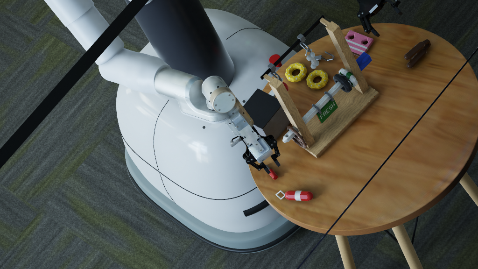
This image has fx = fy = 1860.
Is the yellow spotted ring @ x=296, y=77 more than 0.03 meters wide, edge to edge? Return JSON.

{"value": true}

